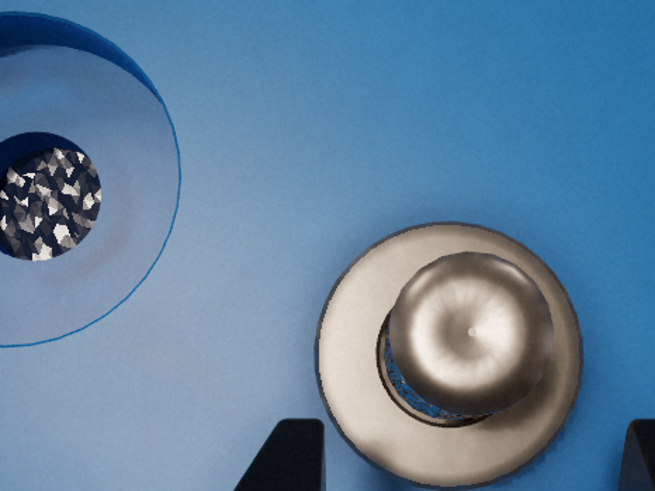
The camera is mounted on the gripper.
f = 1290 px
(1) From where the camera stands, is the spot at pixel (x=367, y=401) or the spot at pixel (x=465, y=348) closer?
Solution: the spot at pixel (x=465, y=348)
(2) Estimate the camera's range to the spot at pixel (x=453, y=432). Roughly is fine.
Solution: 15 cm
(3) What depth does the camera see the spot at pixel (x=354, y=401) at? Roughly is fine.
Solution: 16 cm
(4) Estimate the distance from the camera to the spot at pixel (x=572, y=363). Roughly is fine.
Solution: 16 cm
